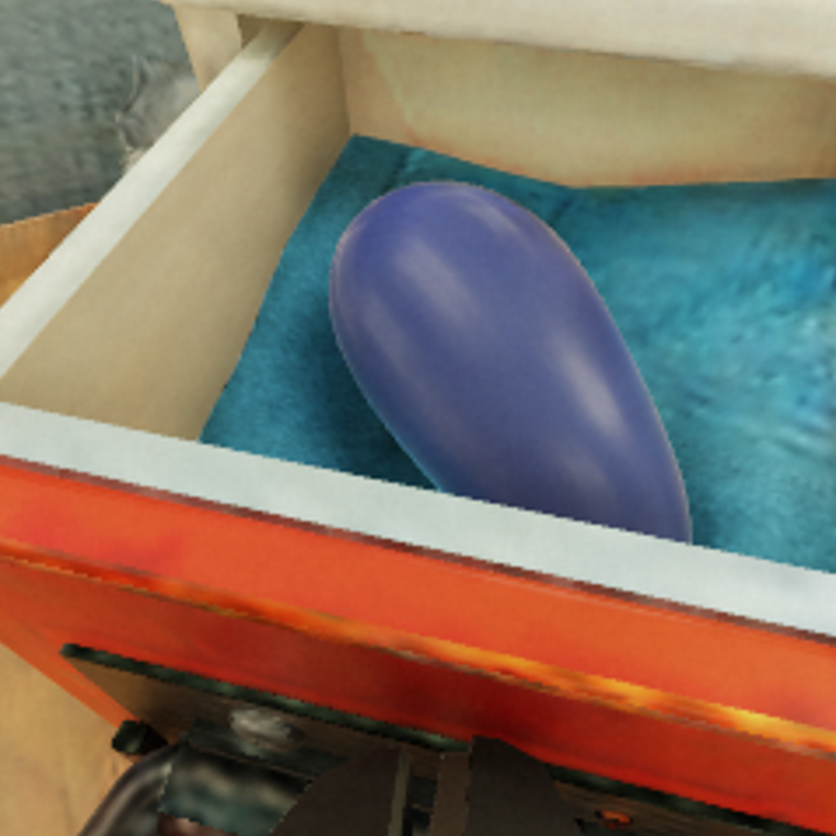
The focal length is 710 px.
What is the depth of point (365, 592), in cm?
5.9
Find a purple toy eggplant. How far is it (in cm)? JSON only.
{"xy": [494, 369], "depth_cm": 9.4}
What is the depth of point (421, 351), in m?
0.098
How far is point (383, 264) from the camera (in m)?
0.102
